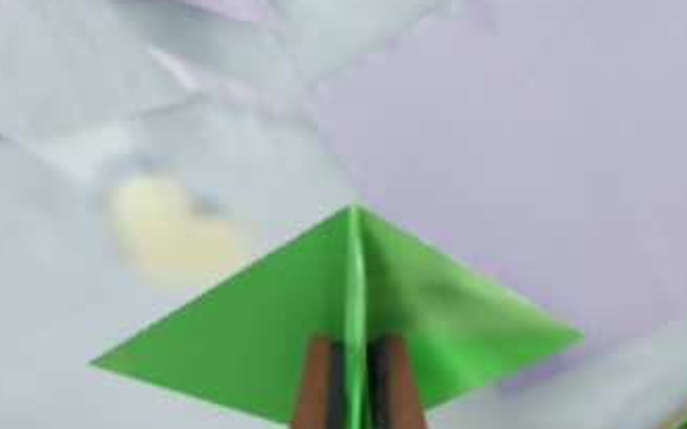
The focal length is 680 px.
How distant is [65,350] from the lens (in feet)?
0.901

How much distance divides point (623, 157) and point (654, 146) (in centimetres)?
1.1

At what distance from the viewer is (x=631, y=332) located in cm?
26.3

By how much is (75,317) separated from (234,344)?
0.134 m

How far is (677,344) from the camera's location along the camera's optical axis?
0.881 feet

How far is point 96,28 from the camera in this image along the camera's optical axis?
220 mm

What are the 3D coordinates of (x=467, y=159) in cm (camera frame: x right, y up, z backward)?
(4.3, 1.9, -23.4)

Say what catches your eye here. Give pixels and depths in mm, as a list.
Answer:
- lilac paper square (554,84): 223 mm

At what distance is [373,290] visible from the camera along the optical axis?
0.153 meters

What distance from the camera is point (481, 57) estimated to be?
8.64 inches

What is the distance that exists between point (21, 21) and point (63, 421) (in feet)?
0.546

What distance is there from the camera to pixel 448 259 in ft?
0.488

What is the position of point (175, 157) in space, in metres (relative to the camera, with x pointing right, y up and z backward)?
(-0.058, 0.020, -0.239)

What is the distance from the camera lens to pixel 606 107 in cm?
22.6

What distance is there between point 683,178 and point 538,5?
82 millimetres
